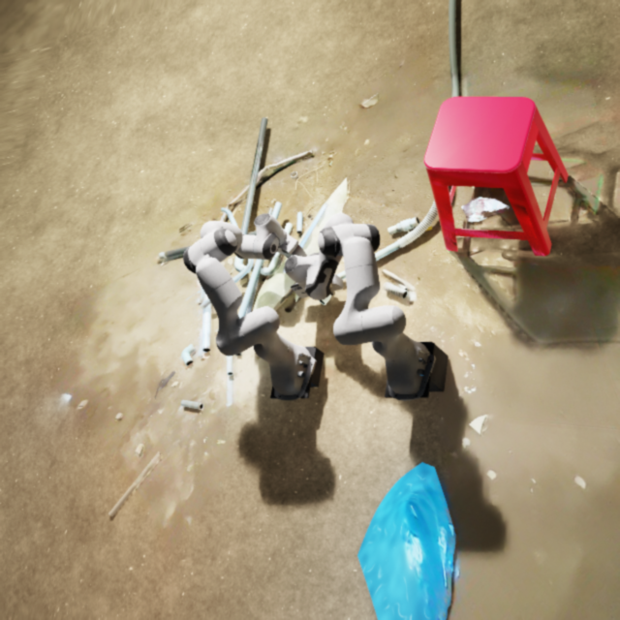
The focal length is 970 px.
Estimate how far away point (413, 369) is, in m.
3.38
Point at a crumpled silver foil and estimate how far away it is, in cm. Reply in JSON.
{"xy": [480, 207], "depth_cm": 371.9}
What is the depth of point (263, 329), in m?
3.44
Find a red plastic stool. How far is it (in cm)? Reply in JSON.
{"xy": [462, 149], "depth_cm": 330.4}
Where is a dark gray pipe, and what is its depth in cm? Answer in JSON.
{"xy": [264, 120], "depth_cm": 455.2}
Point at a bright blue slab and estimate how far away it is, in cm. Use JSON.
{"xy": [408, 566], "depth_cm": 331.5}
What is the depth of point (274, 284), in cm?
407.1
